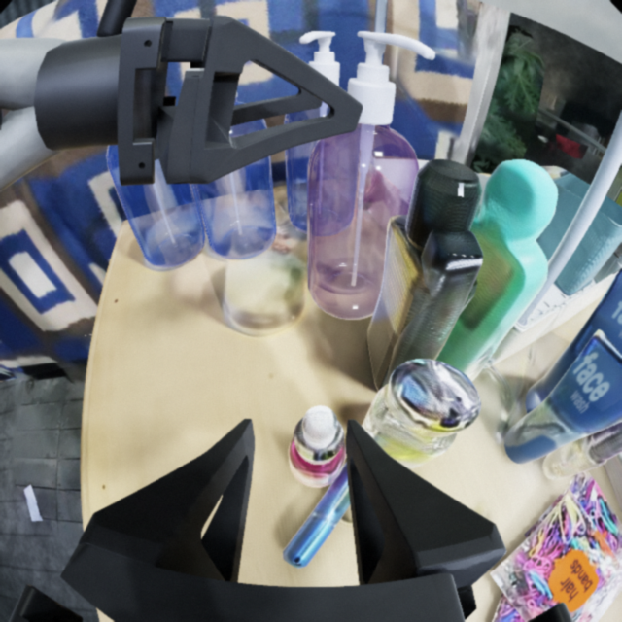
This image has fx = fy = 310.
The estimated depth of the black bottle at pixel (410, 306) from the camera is 13.5 centimetres.
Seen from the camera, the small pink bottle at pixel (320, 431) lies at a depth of 10.8 centimetres.
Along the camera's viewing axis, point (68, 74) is 6.8 centimetres out.
